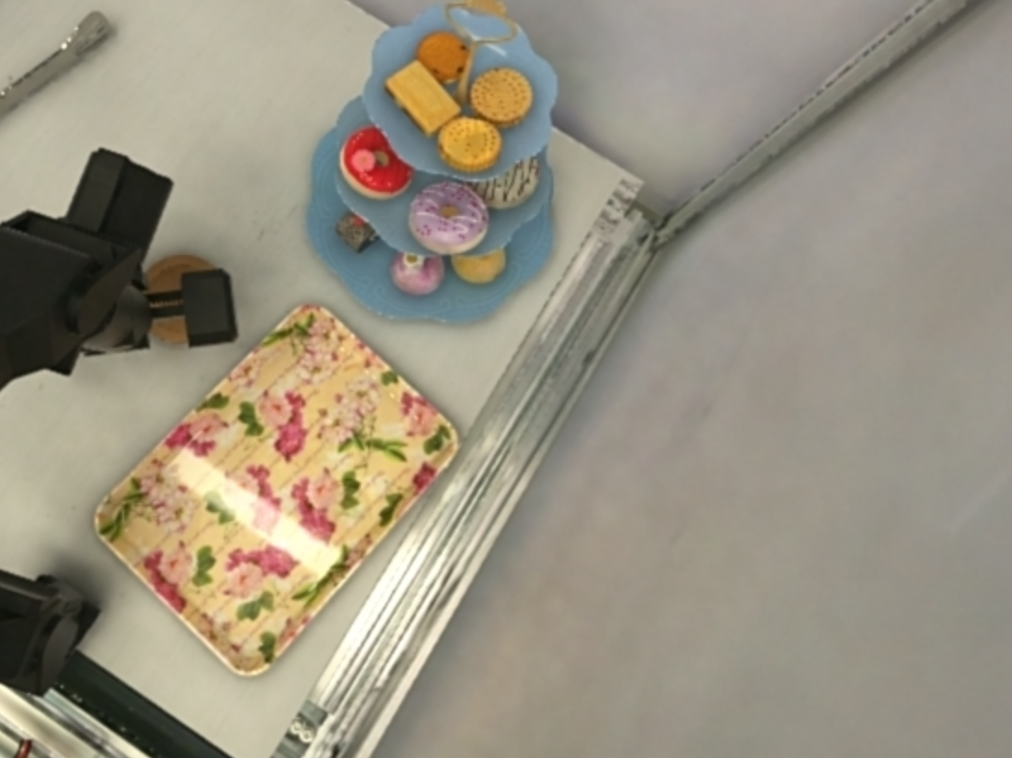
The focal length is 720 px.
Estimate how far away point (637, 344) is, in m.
0.686
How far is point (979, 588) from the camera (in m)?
0.193
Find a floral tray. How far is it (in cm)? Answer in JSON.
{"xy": [254, 533], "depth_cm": 67.5}
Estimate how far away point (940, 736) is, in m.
0.179
